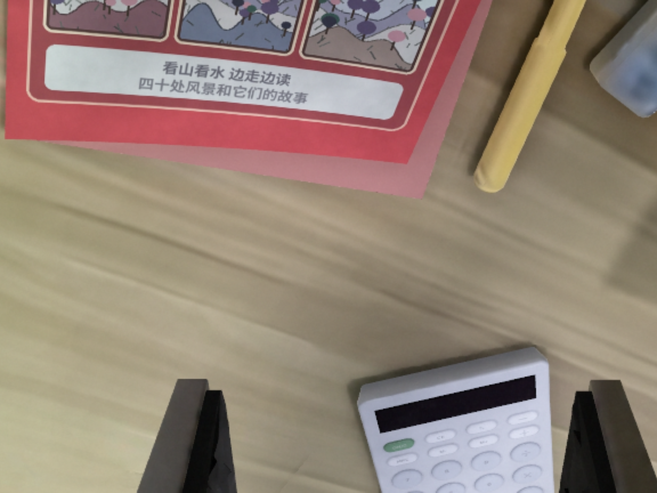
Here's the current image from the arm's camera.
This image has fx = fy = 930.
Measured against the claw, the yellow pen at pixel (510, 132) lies right.
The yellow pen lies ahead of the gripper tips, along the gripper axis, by 20.9 centimetres.
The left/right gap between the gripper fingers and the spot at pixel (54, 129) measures 11.5 centimetres left.
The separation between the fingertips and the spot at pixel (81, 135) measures 22.5 centimetres.
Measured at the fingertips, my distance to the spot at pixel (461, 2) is 19.2 centimetres.
